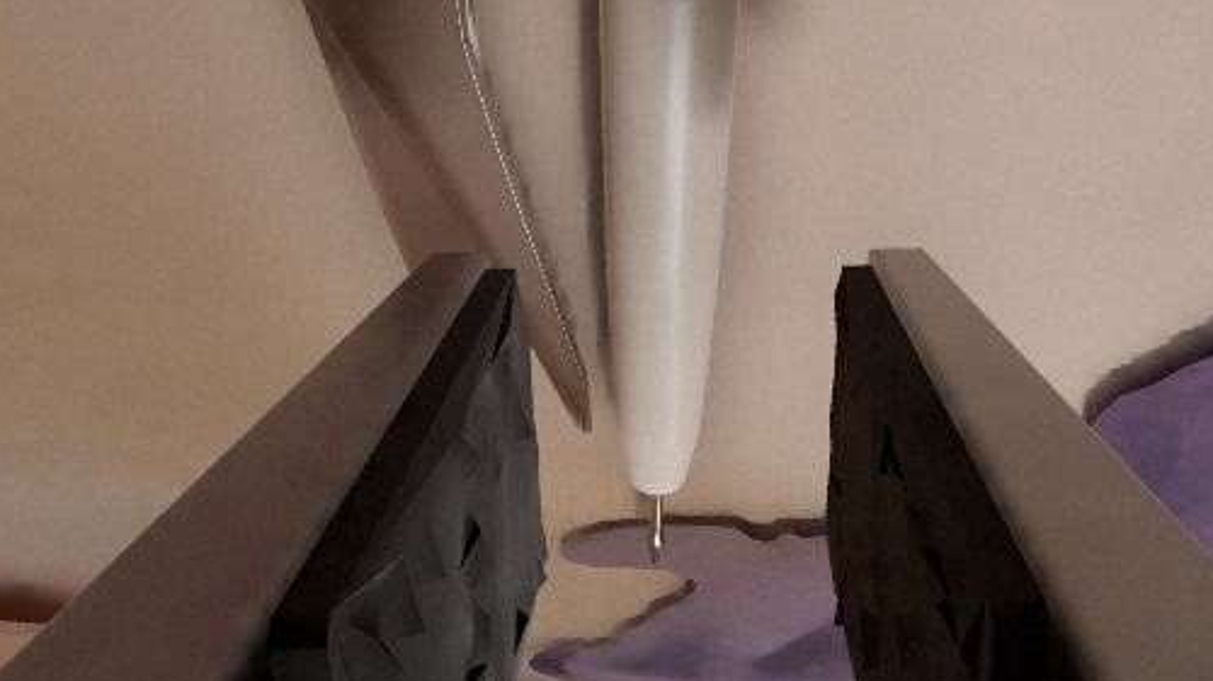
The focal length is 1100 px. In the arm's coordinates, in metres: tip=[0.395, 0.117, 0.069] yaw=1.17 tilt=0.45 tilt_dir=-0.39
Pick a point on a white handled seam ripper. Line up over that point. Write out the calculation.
White handled seam ripper: at (668, 18)
Spot straight below the gripper: (681, 221)
Gap right in the picture ~ -0.001 m
Gap up in the picture ~ 0.019 m
Picture right, in the arm's axes = (cos(yaw), sin(yaw)) = (cos(1.17), sin(1.17)) = (0.390, 0.921)
Picture up, in the arm's axes = (-sin(yaw), cos(yaw)) = (-0.921, 0.390)
Move = gap right * picture right + gap up * picture up = -0.001 * (0.390, 0.921) + 0.019 * (-0.921, 0.390) = (-0.018, 0.006) m
New position = tip + move = (0.395, 0.117) + (-0.018, 0.006) = (0.377, 0.123) m
Distance to move = sqrt((-0.018)**2 + 0.006**2) = 0.019 m
Lined up already (within 0.02 m)? 0.019 < 0.02, so yes
